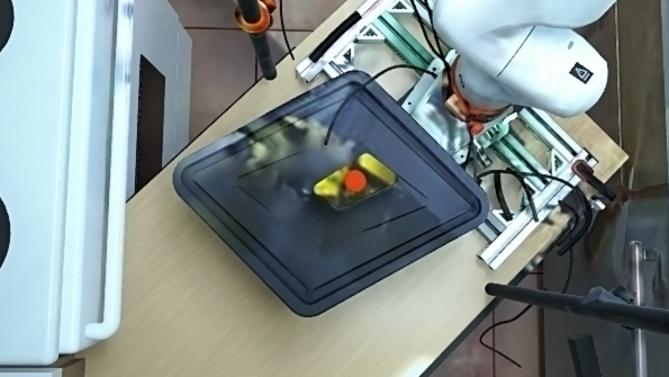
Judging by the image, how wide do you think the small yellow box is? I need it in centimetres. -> 5.7
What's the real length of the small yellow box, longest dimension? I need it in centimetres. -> 10.2
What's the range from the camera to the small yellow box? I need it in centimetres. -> 103.8
